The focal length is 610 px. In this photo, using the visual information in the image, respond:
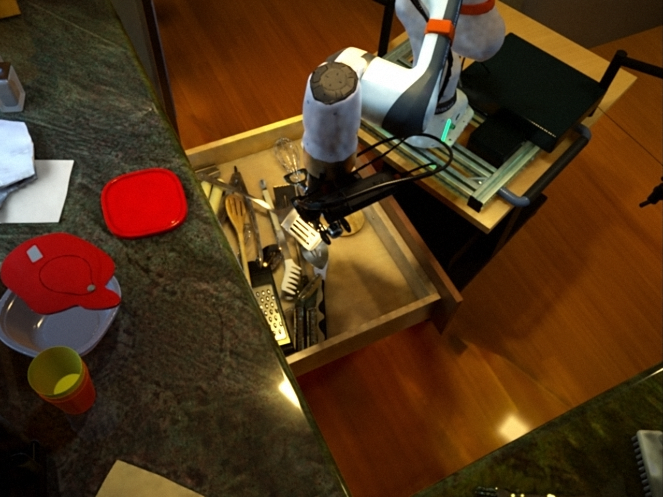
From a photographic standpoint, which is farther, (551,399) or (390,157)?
(551,399)

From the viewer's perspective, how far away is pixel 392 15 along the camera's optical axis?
5.455 ft

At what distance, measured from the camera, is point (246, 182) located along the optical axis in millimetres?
1494

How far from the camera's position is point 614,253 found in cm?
238.0

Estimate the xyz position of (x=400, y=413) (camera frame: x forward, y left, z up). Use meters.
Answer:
(1.978, -0.221, -0.532)

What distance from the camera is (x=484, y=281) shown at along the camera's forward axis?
7.456 feet

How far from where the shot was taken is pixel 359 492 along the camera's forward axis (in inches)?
72.31

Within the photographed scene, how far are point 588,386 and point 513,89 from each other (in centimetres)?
106.9

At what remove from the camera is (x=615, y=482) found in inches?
39.20

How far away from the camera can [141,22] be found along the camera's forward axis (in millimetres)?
1808

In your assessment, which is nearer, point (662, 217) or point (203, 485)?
point (203, 485)

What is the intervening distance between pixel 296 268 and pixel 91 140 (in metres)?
0.521

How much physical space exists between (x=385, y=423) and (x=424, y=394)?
16.9cm

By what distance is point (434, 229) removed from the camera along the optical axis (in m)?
2.094

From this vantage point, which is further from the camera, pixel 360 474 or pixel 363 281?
pixel 360 474

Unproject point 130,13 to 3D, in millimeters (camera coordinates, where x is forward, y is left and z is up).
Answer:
(1766, 580, 677)

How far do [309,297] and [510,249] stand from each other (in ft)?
4.203
